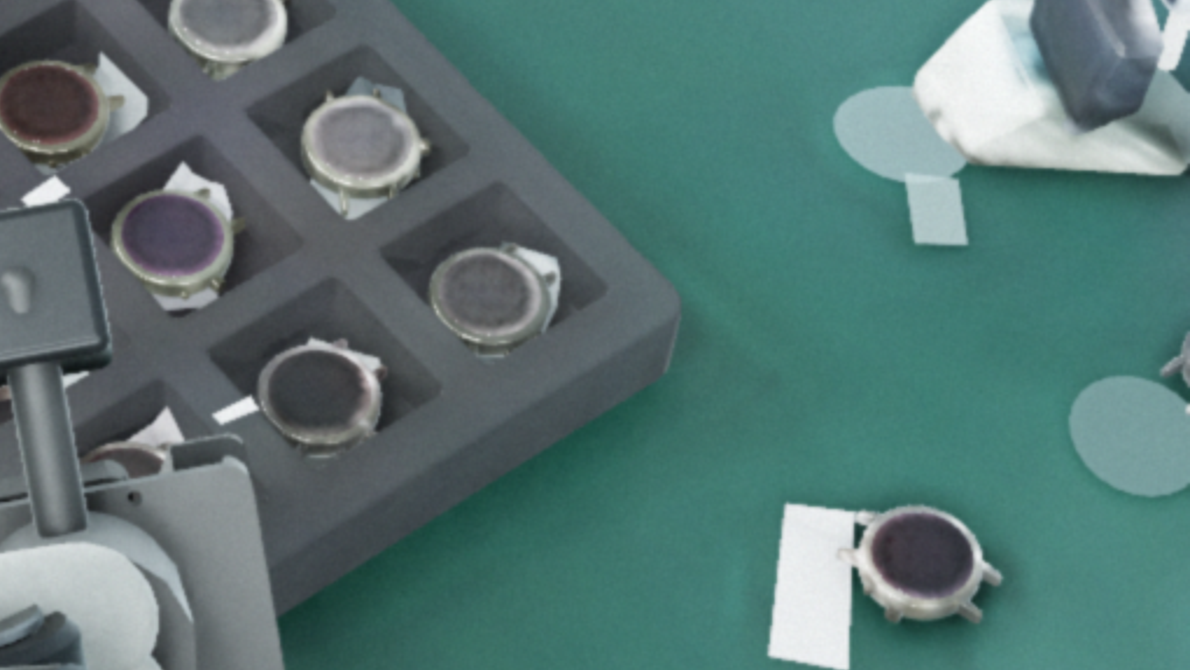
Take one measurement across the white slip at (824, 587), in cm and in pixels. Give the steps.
Real size ≈ 2.4 cm
Opposite edges: (777, 582), (851, 590)
Size in the image = √((851 - 777)² + (590 - 582)²) = 74 px
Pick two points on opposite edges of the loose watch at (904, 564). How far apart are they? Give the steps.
Real size ≈ 4.5 cm
Opposite edges: (849, 564), (987, 564)
Size in the image = 987 - 849 = 138 px
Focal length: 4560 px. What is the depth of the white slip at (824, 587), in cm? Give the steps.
Depth = focal length · real size / size in the image = 4560 · 2.4 / 74 = 147.9 cm
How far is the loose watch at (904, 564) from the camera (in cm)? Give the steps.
Depth = focal length · real size / size in the image = 4560 · 4.5 / 138 = 148.7 cm
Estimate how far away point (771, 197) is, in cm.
157.0
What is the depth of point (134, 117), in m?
1.544
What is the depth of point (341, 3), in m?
1.552
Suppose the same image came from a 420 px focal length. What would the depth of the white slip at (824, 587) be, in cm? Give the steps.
Depth = focal length · real size / size in the image = 420 · 2.4 / 74 = 13.6 cm
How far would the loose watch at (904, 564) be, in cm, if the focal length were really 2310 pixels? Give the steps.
Depth = focal length · real size / size in the image = 2310 · 4.5 / 138 = 75.3 cm
